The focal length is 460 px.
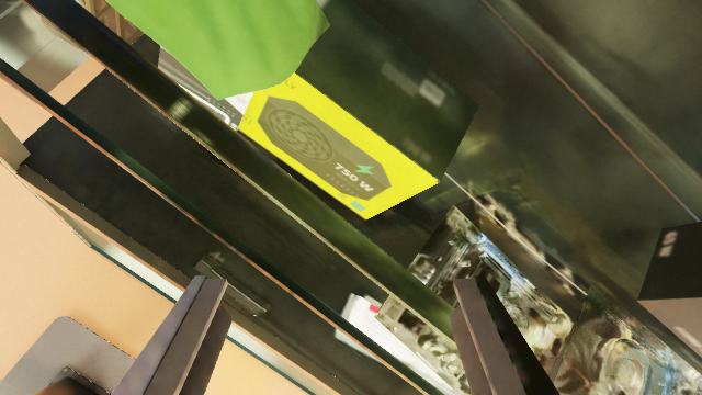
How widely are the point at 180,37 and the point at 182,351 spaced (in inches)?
8.01

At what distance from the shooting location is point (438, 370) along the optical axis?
0.569 meters

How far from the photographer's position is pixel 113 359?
1.447 m

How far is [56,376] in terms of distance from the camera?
1374 mm

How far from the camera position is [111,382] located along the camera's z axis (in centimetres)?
143.0

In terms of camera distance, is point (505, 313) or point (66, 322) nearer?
point (505, 313)

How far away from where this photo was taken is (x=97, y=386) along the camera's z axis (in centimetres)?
140.4

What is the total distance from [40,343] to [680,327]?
1.606 m

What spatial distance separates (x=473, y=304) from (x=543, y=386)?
0.038 m

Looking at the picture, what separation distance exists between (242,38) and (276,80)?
0.035 metres

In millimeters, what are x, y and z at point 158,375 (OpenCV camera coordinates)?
(-52, 48, 124)

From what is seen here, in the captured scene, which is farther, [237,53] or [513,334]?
[237,53]

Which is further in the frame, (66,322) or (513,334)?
(66,322)

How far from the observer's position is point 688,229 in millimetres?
381

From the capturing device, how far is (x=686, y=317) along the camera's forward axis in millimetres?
356

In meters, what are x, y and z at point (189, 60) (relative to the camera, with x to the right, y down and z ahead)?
(-0.098, -0.082, 0.280)

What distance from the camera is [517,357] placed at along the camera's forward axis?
0.426 feet

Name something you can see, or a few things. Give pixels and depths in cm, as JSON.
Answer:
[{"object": "long dark bar", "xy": [212, 268], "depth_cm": 73.5}]
